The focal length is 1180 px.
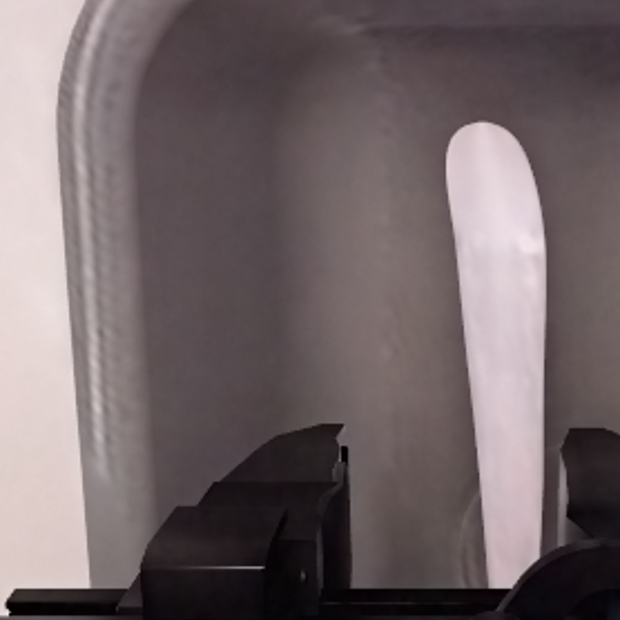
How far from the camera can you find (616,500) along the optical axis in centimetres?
13.3

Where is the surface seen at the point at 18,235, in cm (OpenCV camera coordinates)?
(-4.5, -1.2, 19.2)

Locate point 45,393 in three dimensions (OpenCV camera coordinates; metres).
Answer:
(-0.042, 0.013, 0.196)

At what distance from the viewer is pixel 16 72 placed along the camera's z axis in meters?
0.19

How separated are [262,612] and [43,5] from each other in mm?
104

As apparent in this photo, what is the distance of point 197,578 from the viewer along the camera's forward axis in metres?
0.12

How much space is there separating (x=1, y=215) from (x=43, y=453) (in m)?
0.04

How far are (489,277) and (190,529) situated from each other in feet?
0.32

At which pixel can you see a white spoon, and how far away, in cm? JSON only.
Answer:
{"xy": [498, 340], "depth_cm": 21.2}

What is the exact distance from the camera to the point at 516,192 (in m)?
0.21

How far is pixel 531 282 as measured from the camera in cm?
20.9

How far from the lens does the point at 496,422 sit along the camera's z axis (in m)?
0.21

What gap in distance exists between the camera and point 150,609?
0.400 feet

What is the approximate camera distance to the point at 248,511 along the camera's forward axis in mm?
132
